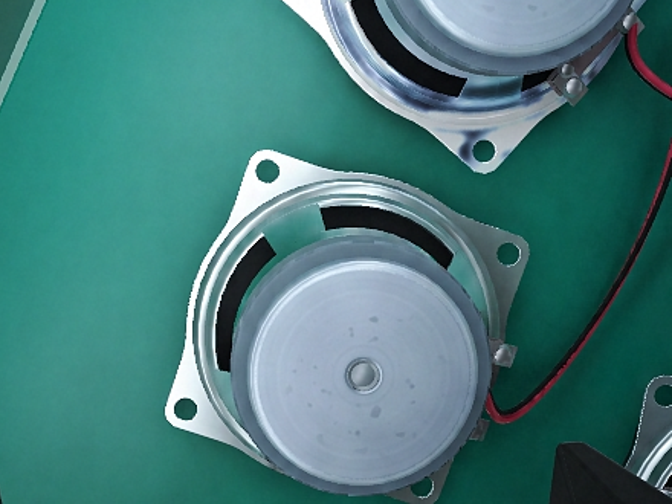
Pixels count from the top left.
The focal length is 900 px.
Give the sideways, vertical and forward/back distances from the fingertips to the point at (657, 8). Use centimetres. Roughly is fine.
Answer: 8 cm right, 3 cm up, 10 cm forward
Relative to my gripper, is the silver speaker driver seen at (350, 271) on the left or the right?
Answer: right
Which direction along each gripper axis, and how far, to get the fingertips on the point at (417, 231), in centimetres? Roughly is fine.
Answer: 3 cm right, 1 cm down, 9 cm forward
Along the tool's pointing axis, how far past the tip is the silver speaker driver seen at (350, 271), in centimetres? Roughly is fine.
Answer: 5 cm
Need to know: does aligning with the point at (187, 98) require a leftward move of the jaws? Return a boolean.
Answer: true
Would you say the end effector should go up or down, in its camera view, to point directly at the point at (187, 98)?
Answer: up
